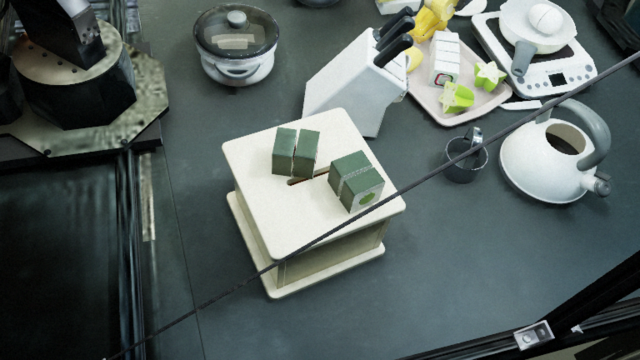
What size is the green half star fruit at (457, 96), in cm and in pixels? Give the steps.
True size: about 4.5 cm
Opposite edges: (450, 113), (462, 85)
Size in pixels = sqrt((462 - 450)^2 + (113 - 85)^2) = 30 px
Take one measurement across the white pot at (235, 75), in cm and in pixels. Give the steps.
True size: about 10.3 cm
Opposite edges: (202, 65), (273, 65)
Size in pixels = 273 - 202 = 71 px
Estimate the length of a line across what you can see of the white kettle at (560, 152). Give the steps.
True size: about 13.7 cm
Opposite edges: (499, 163), (610, 144)
Size in pixels = sqrt((610 - 499)^2 + (163 - 144)^2) = 113 px
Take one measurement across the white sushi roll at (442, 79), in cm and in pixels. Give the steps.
True size: about 4.2 cm
Opposite edges: (441, 89), (446, 61)
Size in pixels = sqrt((446 - 441)^2 + (89 - 61)^2) = 28 px
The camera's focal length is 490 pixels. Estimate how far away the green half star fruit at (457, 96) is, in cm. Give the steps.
Distance from the camera = focal length * true size / size in pixels = 490 * 4.5 / 30 = 73.5 cm
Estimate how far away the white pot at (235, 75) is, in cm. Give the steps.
Distance from the camera = focal length * true size / size in pixels = 490 * 10.3 / 71 = 71.1 cm
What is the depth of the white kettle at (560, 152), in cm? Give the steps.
Distance from the camera = focal length * true size / size in pixels = 490 * 13.7 / 113 = 59.4 cm
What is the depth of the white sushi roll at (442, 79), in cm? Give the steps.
Distance from the camera = focal length * true size / size in pixels = 490 * 4.2 / 28 = 73.5 cm
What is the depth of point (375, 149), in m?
0.69
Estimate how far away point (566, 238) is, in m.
0.63
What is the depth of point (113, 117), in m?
0.63
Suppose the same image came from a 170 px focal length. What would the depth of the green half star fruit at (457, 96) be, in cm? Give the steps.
Distance from the camera = focal length * true size / size in pixels = 170 * 4.5 / 30 = 25.5 cm
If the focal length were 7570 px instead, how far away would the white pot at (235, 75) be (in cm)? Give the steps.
Distance from the camera = focal length * true size / size in pixels = 7570 * 10.3 / 71 = 1098.2 cm
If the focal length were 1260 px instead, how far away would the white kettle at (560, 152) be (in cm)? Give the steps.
Distance from the camera = focal length * true size / size in pixels = 1260 * 13.7 / 113 = 152.8 cm
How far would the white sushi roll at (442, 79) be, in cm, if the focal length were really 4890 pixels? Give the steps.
Distance from the camera = focal length * true size / size in pixels = 4890 * 4.2 / 28 = 733.5 cm
